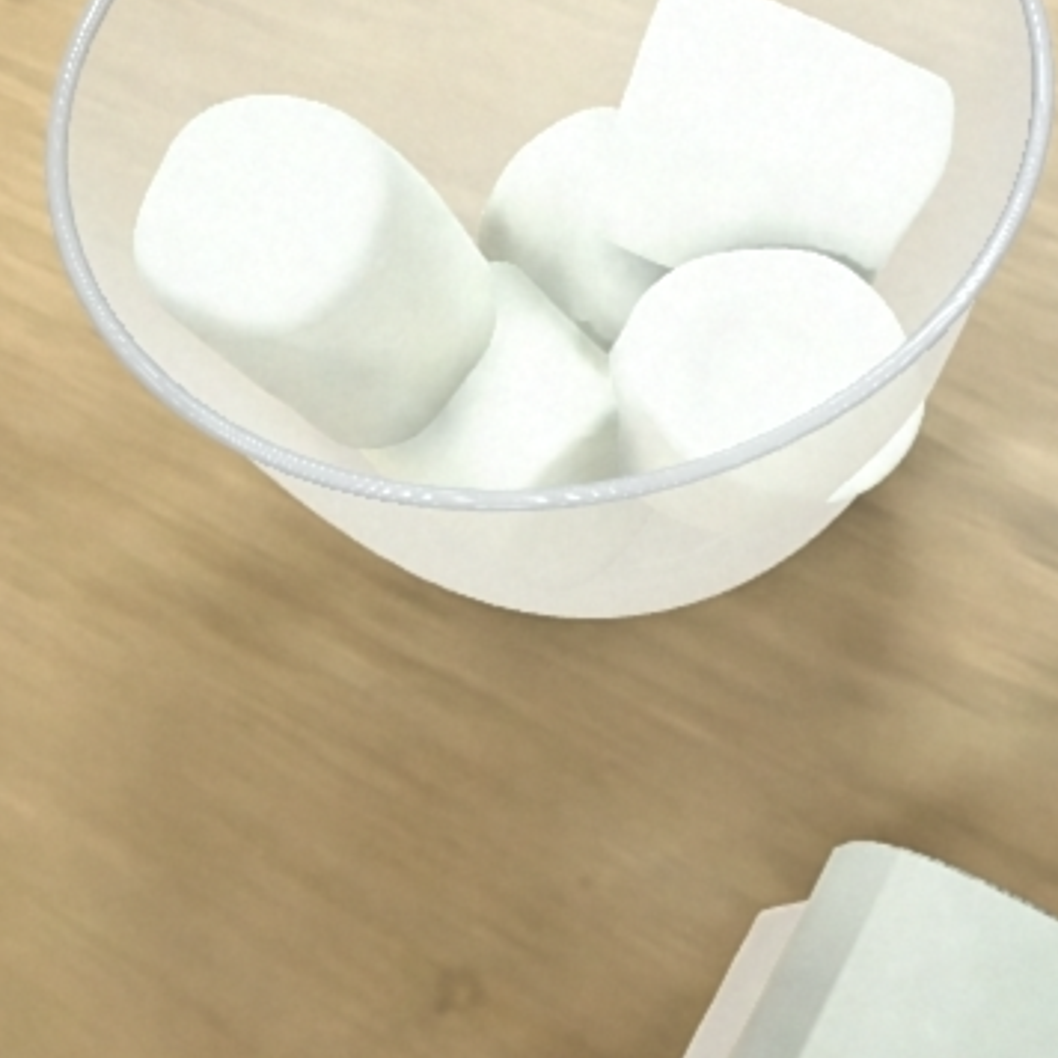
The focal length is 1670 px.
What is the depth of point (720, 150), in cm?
16.7
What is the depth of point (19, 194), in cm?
23.2
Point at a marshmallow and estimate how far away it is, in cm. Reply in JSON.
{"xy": [218, 251], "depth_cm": 15.8}
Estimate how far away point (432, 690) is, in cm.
19.2
